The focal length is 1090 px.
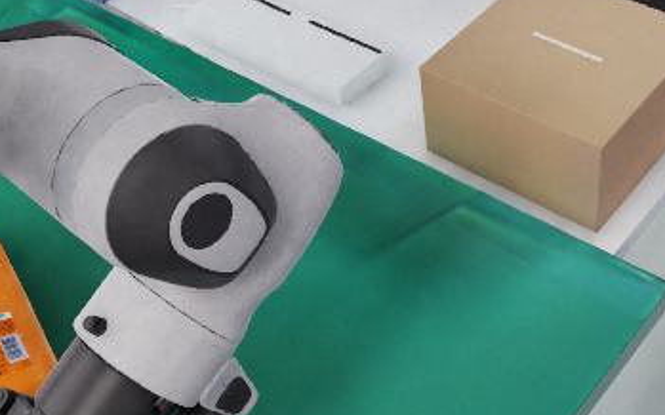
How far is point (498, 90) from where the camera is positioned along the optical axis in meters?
1.038

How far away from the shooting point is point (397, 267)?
103.3 centimetres

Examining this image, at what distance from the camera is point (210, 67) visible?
4.198 feet

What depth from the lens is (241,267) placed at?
1.977 ft

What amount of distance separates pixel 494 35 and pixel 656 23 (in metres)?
0.164

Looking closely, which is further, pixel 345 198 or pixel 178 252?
pixel 345 198

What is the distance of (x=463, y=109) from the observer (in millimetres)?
1070

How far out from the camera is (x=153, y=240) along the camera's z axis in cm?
55.1

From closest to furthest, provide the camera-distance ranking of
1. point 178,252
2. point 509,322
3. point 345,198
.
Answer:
point 178,252 → point 509,322 → point 345,198

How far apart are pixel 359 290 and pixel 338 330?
0.049m

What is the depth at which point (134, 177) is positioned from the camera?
1.773 feet

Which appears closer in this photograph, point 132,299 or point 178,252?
point 178,252

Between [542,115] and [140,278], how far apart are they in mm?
502

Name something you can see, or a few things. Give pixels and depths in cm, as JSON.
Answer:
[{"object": "brown cardboard box", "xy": [544, 134], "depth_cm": 100.9}, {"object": "flat white box", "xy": [357, 67], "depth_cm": 122.9}]

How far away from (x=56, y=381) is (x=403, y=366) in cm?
38.7

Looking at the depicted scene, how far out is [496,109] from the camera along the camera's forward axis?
1035 millimetres

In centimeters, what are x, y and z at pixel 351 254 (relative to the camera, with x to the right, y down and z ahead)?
(1.9, 4.5, 105.2)

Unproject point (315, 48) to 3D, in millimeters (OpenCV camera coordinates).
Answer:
(-20, -186, 1263)
